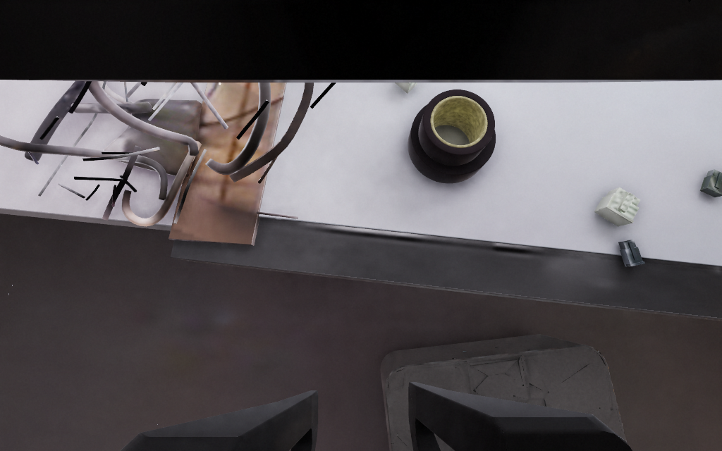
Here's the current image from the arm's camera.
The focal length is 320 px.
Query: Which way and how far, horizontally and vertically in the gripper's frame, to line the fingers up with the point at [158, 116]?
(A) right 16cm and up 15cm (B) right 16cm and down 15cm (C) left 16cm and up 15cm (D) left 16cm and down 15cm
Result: C
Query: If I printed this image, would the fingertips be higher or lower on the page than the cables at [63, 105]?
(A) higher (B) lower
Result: B
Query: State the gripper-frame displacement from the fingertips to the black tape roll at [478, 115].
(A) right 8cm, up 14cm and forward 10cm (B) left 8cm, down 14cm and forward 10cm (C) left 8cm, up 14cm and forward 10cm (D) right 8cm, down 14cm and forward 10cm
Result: A
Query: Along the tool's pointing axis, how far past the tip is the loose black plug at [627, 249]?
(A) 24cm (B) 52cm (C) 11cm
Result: C
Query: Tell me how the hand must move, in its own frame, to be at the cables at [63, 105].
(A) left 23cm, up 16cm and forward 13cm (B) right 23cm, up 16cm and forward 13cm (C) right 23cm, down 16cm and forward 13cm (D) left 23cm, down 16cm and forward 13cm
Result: A
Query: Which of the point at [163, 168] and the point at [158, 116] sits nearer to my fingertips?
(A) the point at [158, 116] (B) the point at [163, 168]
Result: B
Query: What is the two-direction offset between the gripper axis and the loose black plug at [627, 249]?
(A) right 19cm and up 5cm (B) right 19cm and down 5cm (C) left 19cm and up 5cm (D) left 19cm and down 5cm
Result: A
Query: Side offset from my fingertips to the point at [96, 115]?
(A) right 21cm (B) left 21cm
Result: B
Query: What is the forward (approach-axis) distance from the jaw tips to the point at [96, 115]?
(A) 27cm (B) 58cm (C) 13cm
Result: C
